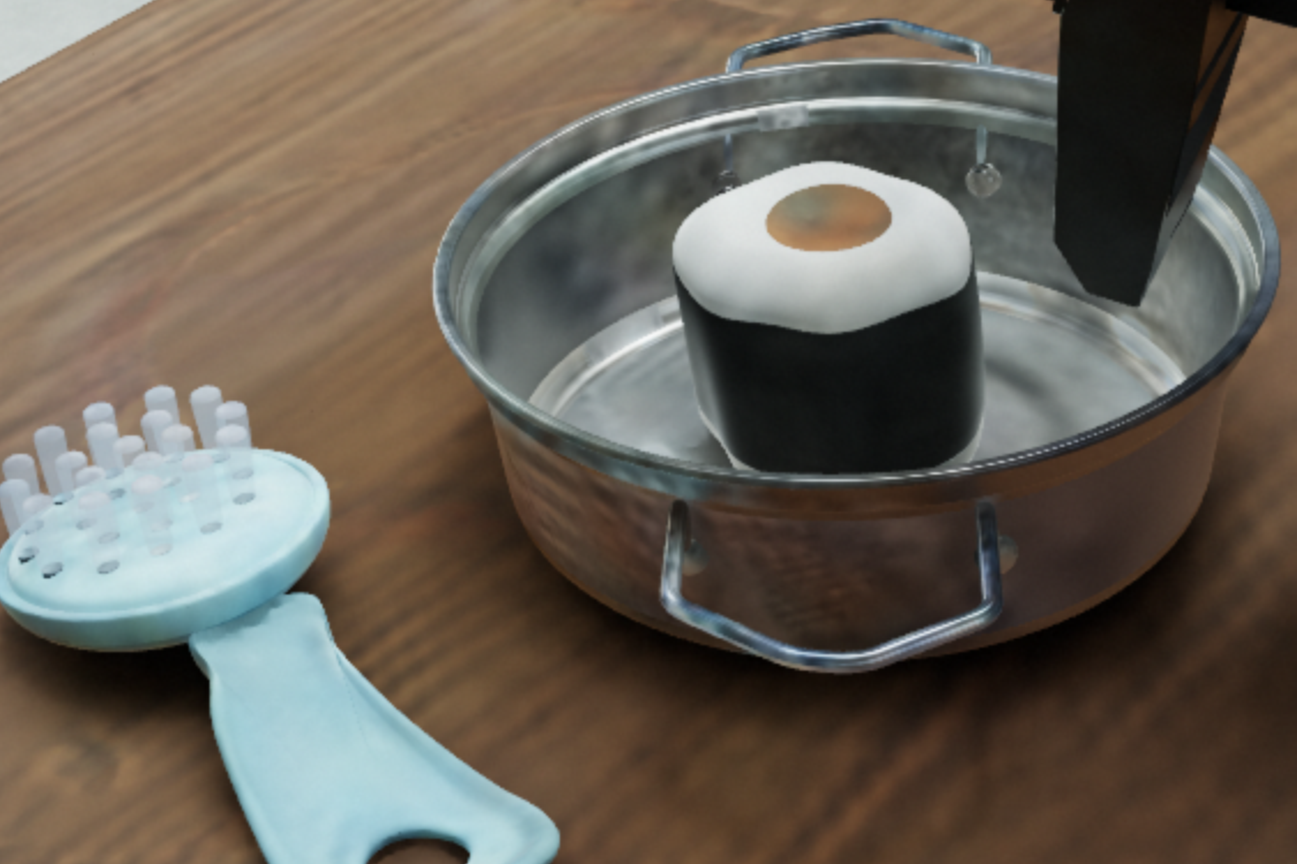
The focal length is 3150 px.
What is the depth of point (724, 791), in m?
0.351
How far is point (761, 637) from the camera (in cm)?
32.9
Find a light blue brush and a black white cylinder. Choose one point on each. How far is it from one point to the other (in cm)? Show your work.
Light blue brush: at (344, 745), depth ≈ 35.8 cm
Black white cylinder: at (842, 365), depth ≈ 37.0 cm
Difference across the image ≈ 7.3 cm
Depth difference = 37.0 − 35.8 = 1.2 cm
Distance = √(difference across the image² + depth difference²) = √(7.3² + 1.2²) = 7.4 cm
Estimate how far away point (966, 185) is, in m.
0.423
